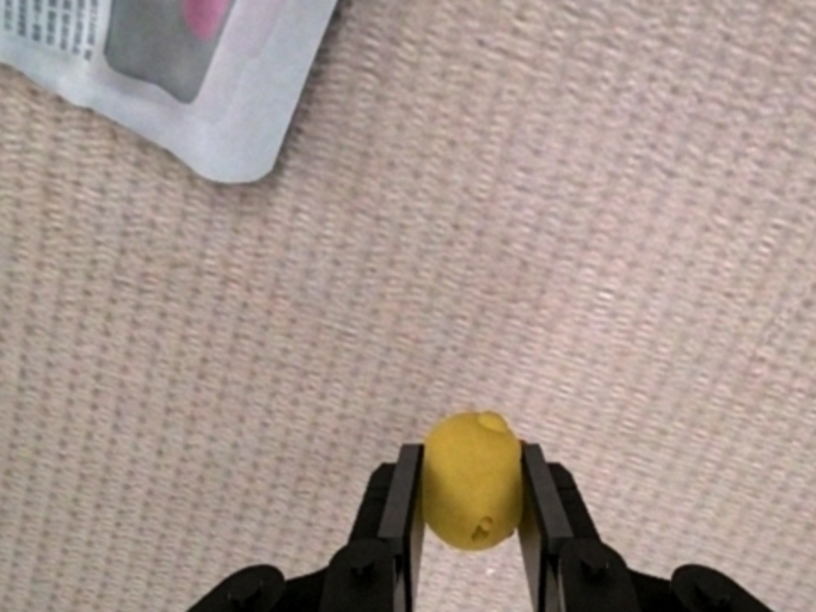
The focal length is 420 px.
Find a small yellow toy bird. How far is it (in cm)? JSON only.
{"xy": [467, 479], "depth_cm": 10.2}
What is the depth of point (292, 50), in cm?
14.8
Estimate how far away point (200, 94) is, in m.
0.147
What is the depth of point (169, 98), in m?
0.146
